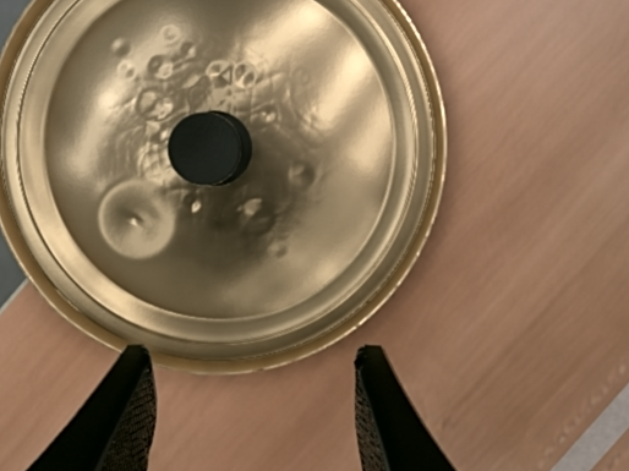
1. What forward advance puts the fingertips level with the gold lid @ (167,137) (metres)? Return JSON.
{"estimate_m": 0.081}
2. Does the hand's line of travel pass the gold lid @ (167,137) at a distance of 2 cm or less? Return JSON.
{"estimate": false}
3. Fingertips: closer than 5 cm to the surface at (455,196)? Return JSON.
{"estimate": false}
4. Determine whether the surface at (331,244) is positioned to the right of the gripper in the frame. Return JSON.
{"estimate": true}
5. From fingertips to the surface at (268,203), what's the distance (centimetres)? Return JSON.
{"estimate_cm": 7.2}
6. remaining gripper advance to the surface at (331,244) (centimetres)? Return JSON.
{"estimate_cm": 7.0}
